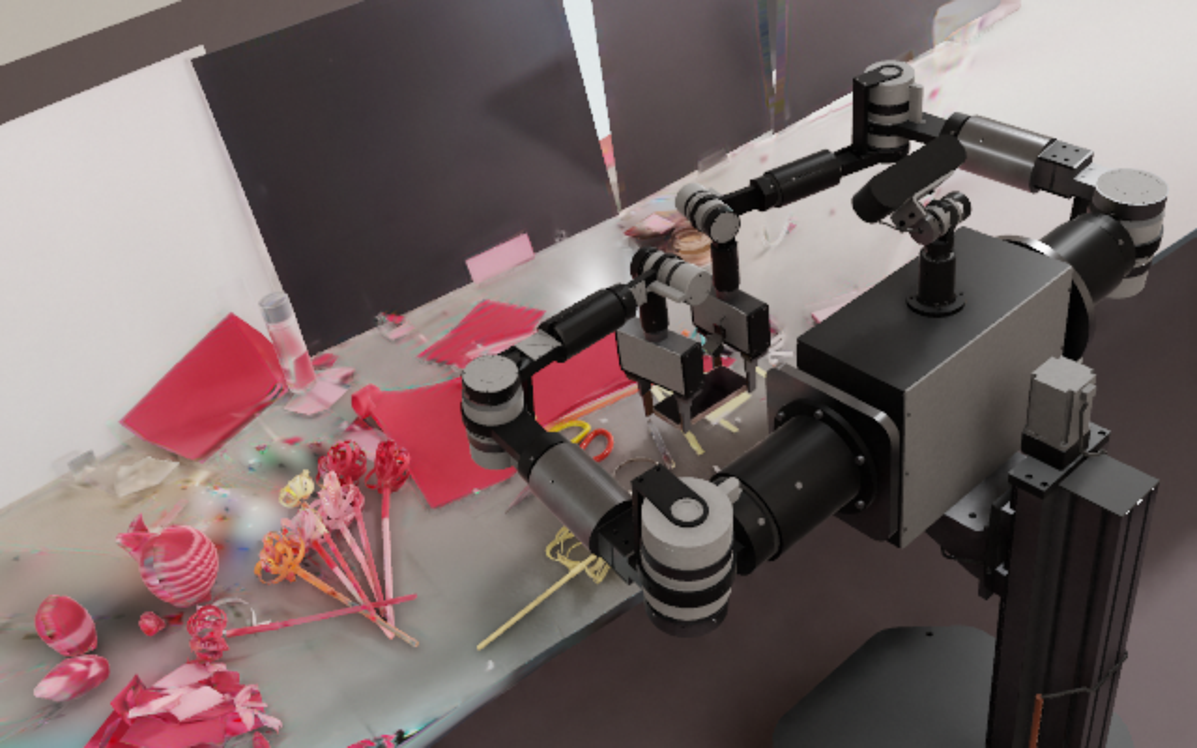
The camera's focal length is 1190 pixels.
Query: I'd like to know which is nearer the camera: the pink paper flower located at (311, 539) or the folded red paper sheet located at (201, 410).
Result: The pink paper flower
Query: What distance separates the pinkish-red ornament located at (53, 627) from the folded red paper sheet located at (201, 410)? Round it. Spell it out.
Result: Fifty-seven centimetres
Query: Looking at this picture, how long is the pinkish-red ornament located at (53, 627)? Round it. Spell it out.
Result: Ten centimetres
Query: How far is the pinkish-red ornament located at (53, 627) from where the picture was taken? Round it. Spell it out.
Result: One hundred seventy-five centimetres
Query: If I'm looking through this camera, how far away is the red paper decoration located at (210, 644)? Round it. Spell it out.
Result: One hundred seventy-one centimetres
